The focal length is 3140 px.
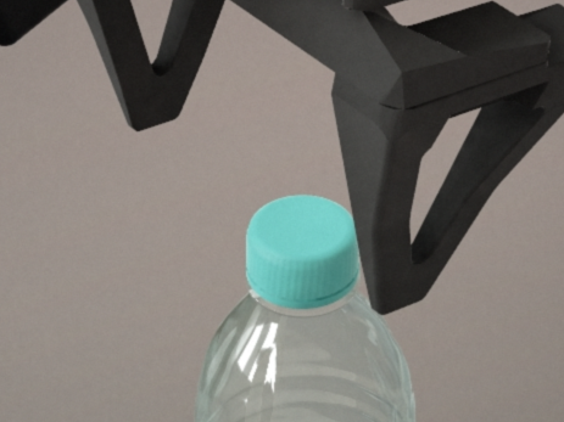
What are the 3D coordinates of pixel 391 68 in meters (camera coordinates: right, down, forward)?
(0.023, -0.030, 0.654)

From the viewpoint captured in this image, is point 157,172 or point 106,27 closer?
point 106,27

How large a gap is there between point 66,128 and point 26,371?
0.935 ft

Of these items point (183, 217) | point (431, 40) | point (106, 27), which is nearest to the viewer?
point (431, 40)

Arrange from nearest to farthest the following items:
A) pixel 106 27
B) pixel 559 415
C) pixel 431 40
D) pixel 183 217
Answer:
pixel 431 40 → pixel 106 27 → pixel 559 415 → pixel 183 217

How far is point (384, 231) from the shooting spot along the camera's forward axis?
2.288ft

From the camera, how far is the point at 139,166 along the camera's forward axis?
2.46 metres

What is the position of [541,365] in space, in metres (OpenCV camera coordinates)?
(0.188, 0.112, 2.272)

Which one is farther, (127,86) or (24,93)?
(24,93)

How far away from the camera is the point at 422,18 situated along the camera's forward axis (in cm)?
259.9

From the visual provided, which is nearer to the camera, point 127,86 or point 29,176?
point 127,86

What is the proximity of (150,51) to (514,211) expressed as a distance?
1.163 ft

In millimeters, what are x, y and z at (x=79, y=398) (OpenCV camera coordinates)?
(-145, 135, 2253)

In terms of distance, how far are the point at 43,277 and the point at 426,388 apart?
31.0 centimetres

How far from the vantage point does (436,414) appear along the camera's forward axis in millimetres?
2235

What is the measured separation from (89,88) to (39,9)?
74.76 inches

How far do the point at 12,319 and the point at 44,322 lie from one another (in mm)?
24

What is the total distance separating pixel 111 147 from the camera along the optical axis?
2.47 meters

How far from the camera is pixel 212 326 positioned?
2.31m

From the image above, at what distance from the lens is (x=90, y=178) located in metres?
2.44

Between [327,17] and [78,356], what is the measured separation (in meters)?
1.63

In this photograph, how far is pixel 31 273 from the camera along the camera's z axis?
2.36 metres

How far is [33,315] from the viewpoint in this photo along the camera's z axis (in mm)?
2323
